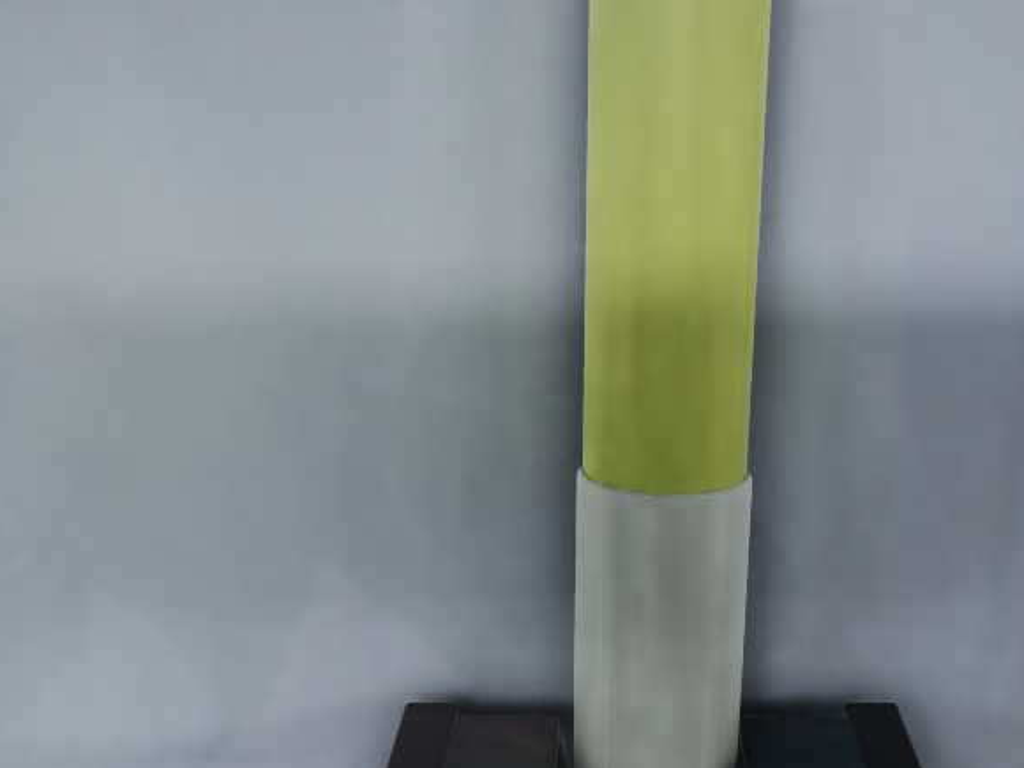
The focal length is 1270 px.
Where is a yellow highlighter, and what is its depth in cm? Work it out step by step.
Position in the image: (692, 336)
Endpoints: (586, 244), (758, 247)
Size in pixels = sqrt((758 - 586)^2 + (247 - 244)^2) = 172 px
Real size: about 1.4 cm
Distance from the camera = focal length * real size / size in pixels = 1270 * 1.4 / 172 = 10.3 cm
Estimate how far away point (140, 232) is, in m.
0.11
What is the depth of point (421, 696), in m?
0.13
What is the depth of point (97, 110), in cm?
10.8
